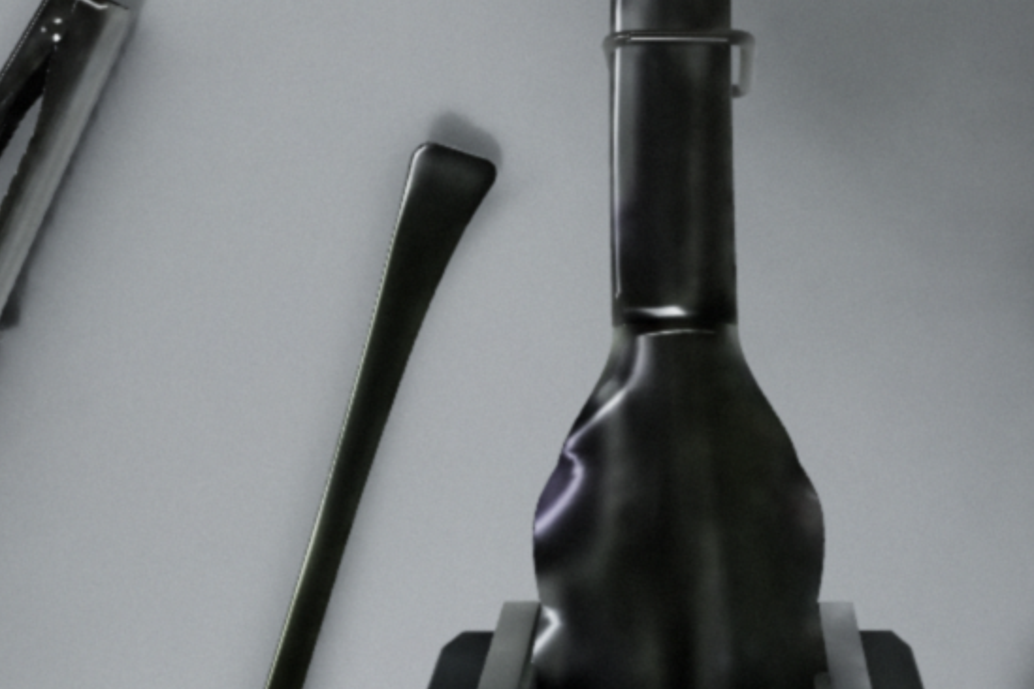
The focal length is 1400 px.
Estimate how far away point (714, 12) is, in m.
0.18
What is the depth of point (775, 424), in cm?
17.5
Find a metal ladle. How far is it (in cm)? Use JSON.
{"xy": [434, 189], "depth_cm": 32.5}
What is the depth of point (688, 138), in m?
0.18
